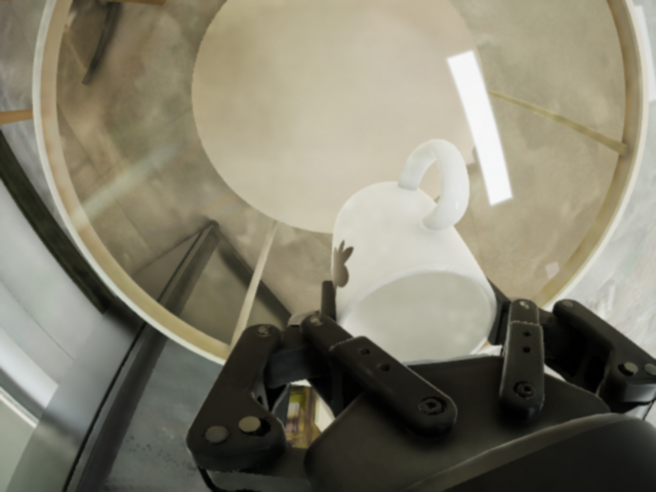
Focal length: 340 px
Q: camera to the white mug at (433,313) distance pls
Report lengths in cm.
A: 17.7
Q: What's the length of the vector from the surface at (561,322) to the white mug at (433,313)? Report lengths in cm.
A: 7.8
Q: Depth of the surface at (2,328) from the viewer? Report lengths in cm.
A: 52.8
